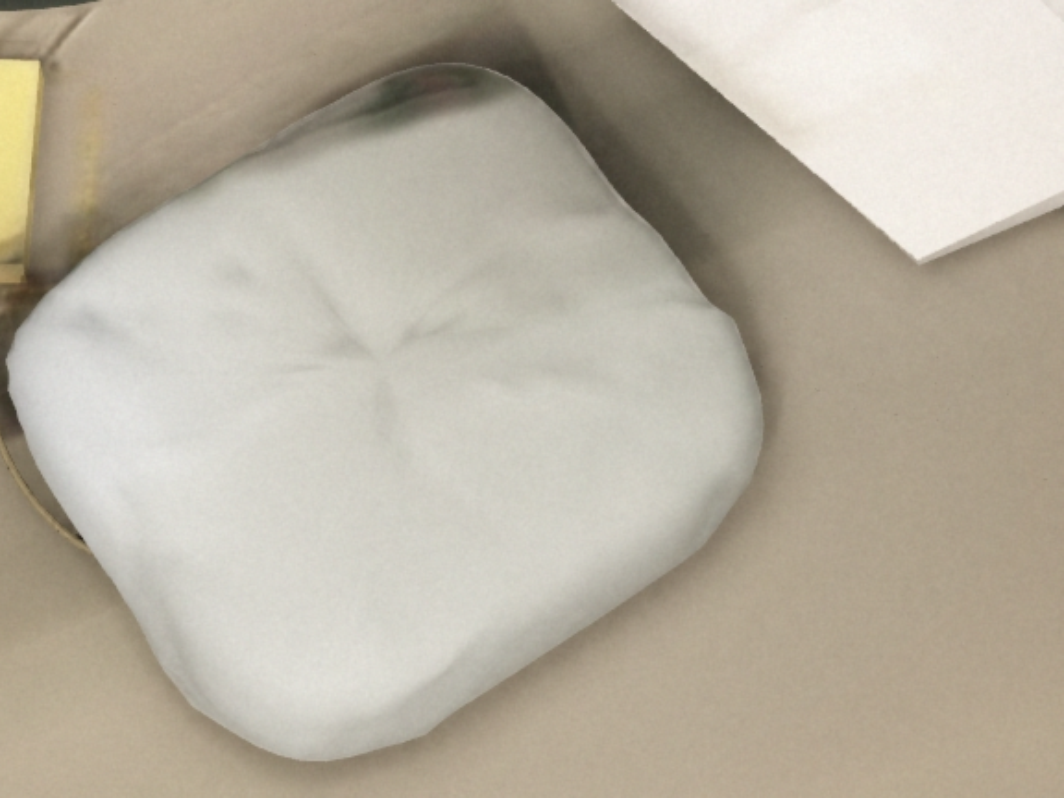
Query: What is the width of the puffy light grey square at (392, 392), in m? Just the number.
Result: 0.27
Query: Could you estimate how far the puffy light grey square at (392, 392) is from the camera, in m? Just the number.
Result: 1.66
